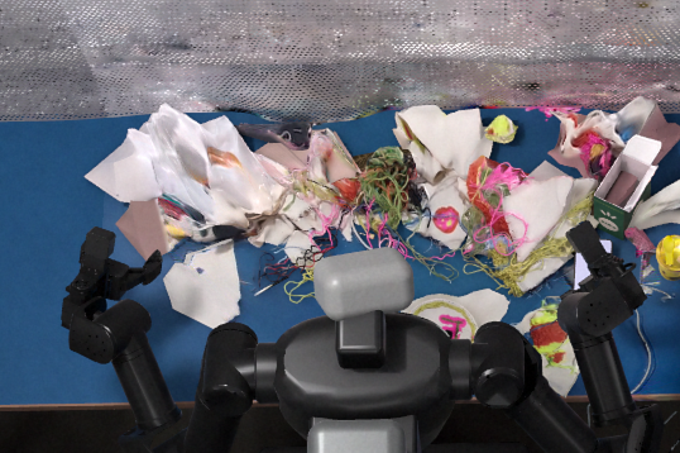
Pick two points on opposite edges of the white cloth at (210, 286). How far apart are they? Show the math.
Actual size ≈ 14.1 cm
Endpoints: (170, 300), (238, 277)
Size in the image = √((238 - 170)² + (300 - 277)²) = 72 px
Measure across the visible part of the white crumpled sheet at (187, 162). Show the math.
Actual size ≈ 32.8 cm
Endpoints: (122, 143), (274, 188)
Size in the image = √((274 - 122)² + (188 - 143)²) = 159 px
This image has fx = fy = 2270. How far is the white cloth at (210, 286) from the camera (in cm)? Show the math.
Distance = focal length · actual size / size in the image = 2270 · 14.1 / 72 = 444.5 cm
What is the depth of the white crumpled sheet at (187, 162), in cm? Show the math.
Distance = focal length · actual size / size in the image = 2270 · 32.8 / 159 = 468.3 cm
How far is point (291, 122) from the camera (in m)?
4.645
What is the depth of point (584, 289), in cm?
411.4
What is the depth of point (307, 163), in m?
4.580
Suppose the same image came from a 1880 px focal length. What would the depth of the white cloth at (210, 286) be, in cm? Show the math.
Distance = focal length · actual size / size in the image = 1880 · 14.1 / 72 = 368.2 cm
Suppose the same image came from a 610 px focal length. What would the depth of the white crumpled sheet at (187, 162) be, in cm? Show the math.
Distance = focal length · actual size / size in the image = 610 · 32.8 / 159 = 125.8 cm
